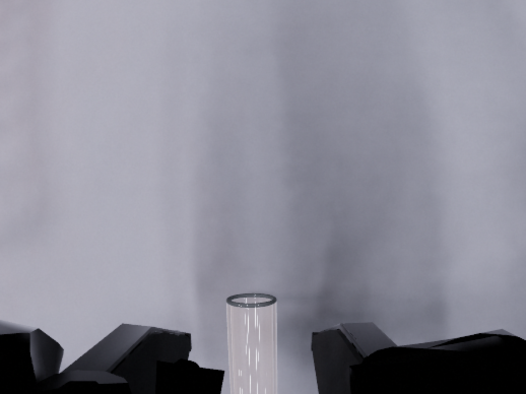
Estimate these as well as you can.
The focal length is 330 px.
- point (377, 222) distance to camera: 0.10 m
- point (92, 72) distance to camera: 0.11 m
- point (151, 270) distance to camera: 0.10 m
